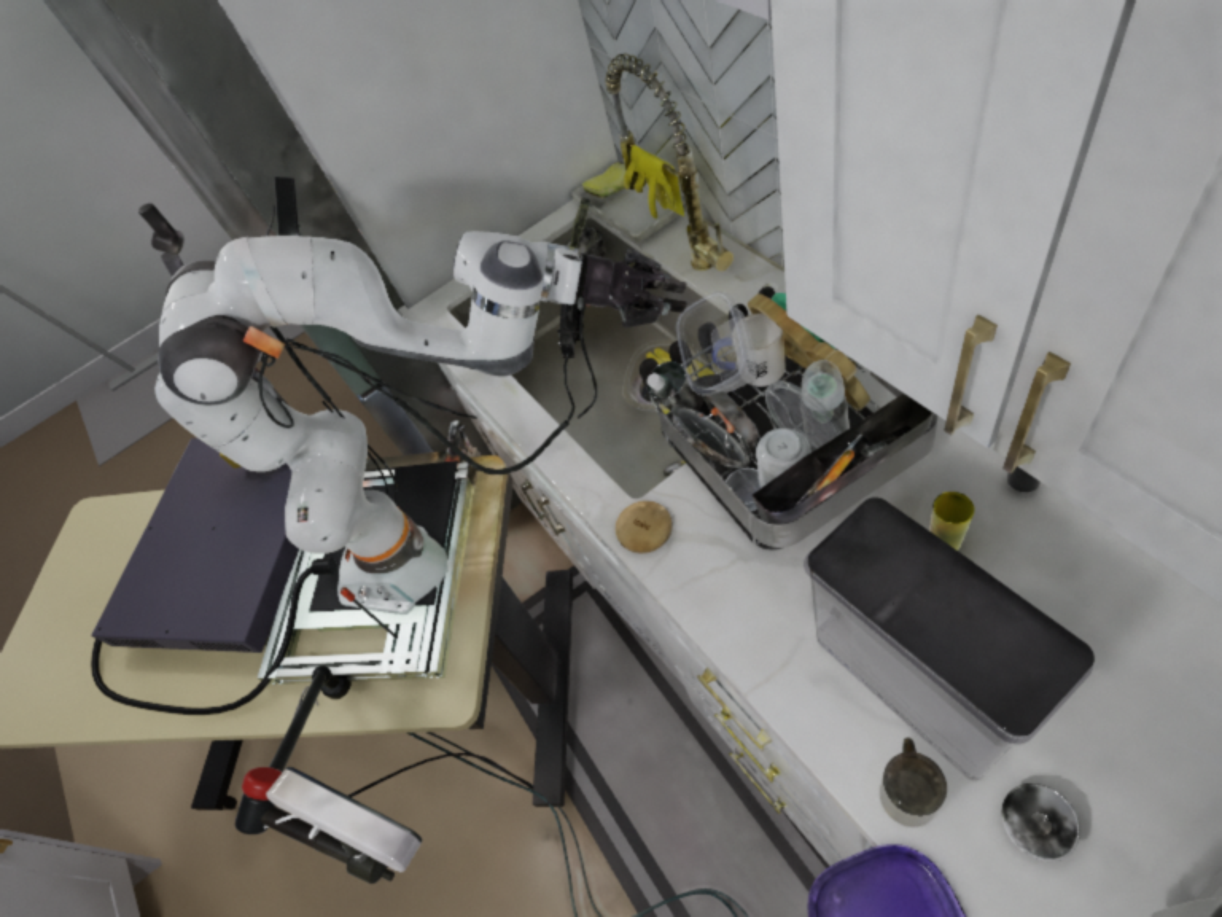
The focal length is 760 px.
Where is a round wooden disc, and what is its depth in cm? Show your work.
Pixel: (642, 534)
Endpoints: (616, 527), (673, 527)
Size in the image = 673 - 616 = 57 px
Real size ≈ 9.5 cm
Depth = focal length × real size / size in the image = 760 × 9.5 / 57 = 126.7 cm
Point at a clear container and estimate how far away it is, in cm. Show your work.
Pixel: (712, 327)
Endpoints: (681, 352), (750, 334)
Size in the image = √((750 - 681)² + (352 - 334)²) = 71 px
Real size ≈ 11.3 cm
Depth = focal length × real size / size in the image = 760 × 11.3 / 71 = 121.0 cm
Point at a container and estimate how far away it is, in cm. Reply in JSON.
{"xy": [863, 650], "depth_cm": 94.6}
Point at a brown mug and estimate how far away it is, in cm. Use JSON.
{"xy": [918, 804], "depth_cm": 87.8}
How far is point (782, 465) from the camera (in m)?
1.105
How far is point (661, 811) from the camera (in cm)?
188.4
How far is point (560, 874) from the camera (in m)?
1.861
